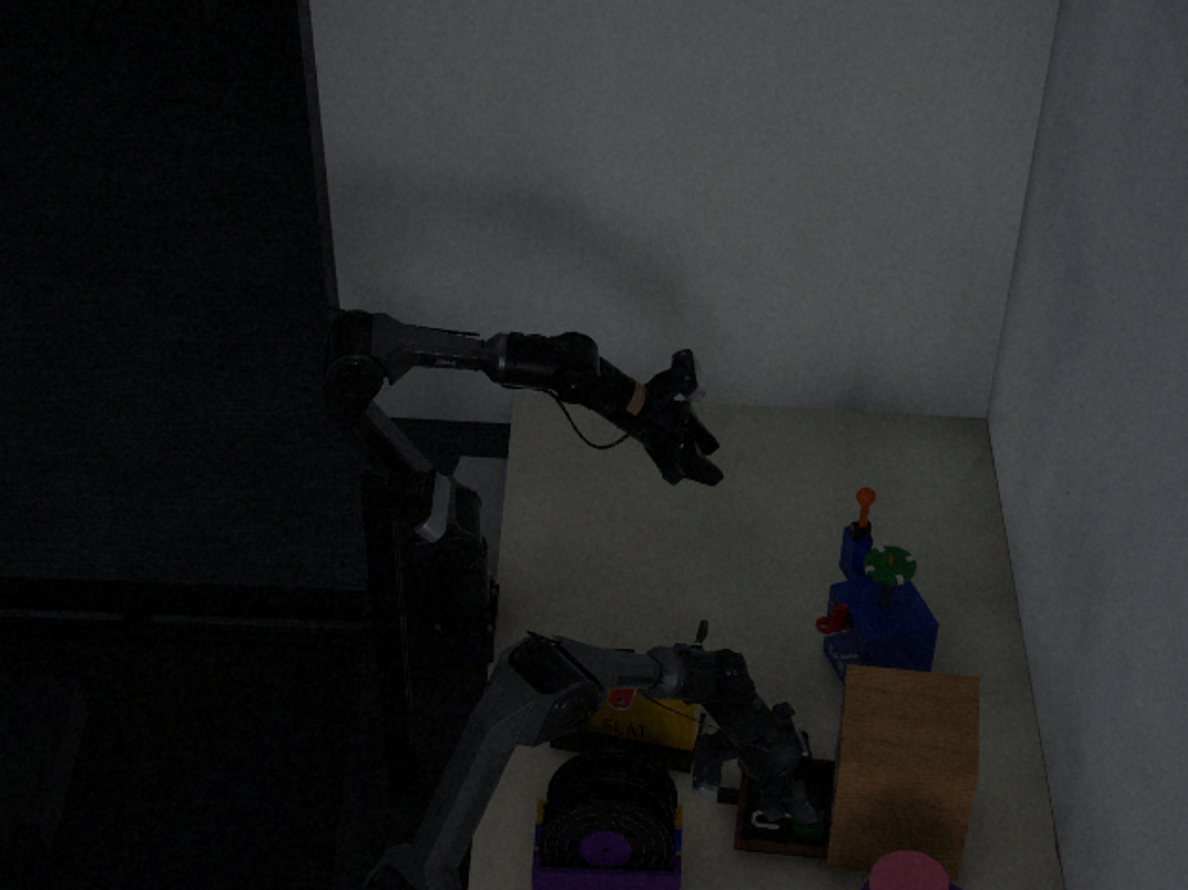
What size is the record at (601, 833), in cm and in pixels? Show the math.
True size ≈ 14.4 cm
Edge pixels: (541, 832), (669, 836)
Apparent size = sqrt((669 - 541)^2 + (836 - 832)^2) = 128 px
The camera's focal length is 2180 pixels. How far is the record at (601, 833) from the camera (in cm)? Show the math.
Depth = focal length * true size / apparent size = 2180 * 14.4 / 128 = 245.2 cm
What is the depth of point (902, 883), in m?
2.288
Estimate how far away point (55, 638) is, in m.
2.762
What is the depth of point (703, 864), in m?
2.555
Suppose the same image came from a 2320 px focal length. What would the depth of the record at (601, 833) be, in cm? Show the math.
Depth = focal length * true size / apparent size = 2320 * 14.4 / 128 = 261.0 cm
